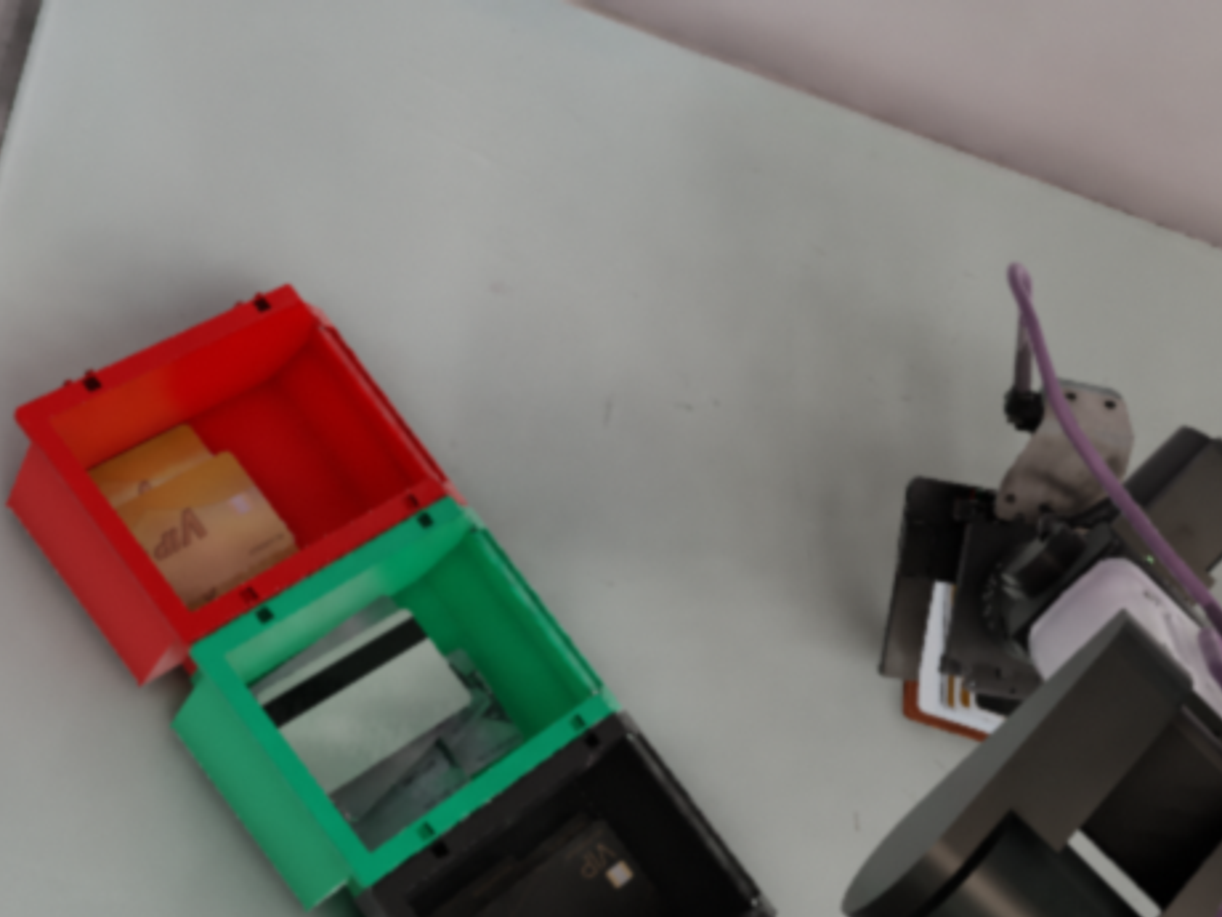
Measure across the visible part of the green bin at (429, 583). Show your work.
Actual span ≈ 17.2 cm
Opposite edges: (228, 803), (533, 587)
Apparent span = sqrt((533 - 228)^2 + (803 - 587)^2) = 374 px
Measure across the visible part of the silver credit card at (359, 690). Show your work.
Actual span ≈ 5.4 cm
Opposite edges: (332, 648), (396, 749)
Apparent span = sqrt((396 - 332)^2 + (749 - 648)^2) = 120 px
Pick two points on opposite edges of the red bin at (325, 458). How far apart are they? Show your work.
Actual span ≈ 16.8 cm
Opposite edges: (56, 570), (371, 377)
Apparent span = sqrt((371 - 56)^2 + (570 - 377)^2) = 369 px
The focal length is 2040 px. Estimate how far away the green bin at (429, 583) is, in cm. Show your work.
Distance from the camera = focal length * actual span / apparent span = 2040 * 17.2 / 374 = 93.8 cm
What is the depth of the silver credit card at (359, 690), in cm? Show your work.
Distance from the camera = focal length * actual span / apparent span = 2040 * 5.4 / 120 = 91.8 cm
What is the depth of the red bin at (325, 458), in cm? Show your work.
Distance from the camera = focal length * actual span / apparent span = 2040 * 16.8 / 369 = 92.9 cm
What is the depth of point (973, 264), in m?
1.271
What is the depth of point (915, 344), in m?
1.214
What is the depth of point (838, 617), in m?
1.094
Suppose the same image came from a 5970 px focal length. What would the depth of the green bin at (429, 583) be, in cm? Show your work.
Distance from the camera = focal length * actual span / apparent span = 5970 * 17.2 / 374 = 274.6 cm
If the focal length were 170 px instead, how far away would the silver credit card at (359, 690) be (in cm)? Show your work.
Distance from the camera = focal length * actual span / apparent span = 170 * 5.4 / 120 = 7.7 cm
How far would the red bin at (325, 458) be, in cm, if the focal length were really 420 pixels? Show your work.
Distance from the camera = focal length * actual span / apparent span = 420 * 16.8 / 369 = 19.1 cm
